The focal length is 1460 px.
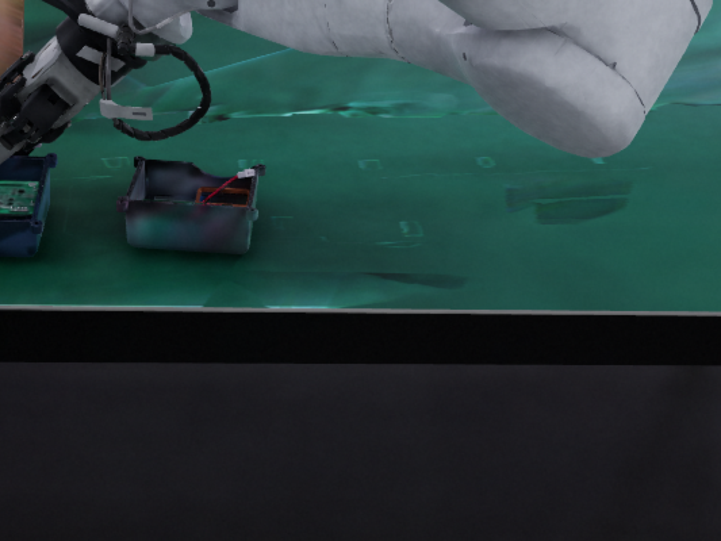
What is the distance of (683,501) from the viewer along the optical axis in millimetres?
2089

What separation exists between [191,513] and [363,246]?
39.86 inches

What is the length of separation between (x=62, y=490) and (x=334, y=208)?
1.041 m

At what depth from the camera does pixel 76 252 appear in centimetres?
104.2

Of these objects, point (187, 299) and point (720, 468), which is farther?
point (720, 468)

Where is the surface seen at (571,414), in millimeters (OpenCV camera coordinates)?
(323, 221, 2244)

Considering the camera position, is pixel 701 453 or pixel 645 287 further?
pixel 701 453

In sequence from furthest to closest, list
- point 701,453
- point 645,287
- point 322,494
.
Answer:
point 701,453 > point 322,494 > point 645,287

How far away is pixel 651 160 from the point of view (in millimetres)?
1224

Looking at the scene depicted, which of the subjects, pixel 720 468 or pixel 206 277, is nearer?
pixel 206 277

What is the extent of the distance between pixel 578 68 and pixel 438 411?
152.7cm

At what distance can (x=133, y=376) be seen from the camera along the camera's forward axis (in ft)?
7.380

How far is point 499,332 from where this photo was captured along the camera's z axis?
40.33 inches

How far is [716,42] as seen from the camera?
1.450 m

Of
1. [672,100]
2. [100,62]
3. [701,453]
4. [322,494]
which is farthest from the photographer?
[701,453]

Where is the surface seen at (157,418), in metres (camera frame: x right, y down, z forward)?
(-0.301, 0.220, 2.166)

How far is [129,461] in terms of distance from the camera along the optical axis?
2.078 m

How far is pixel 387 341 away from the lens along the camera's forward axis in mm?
1021

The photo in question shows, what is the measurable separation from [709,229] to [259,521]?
1023 mm

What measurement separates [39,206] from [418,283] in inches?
10.78

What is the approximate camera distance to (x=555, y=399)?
7.458ft

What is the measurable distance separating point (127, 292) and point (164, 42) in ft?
0.570

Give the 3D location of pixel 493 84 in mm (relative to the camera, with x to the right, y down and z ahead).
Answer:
(70, -98, 773)
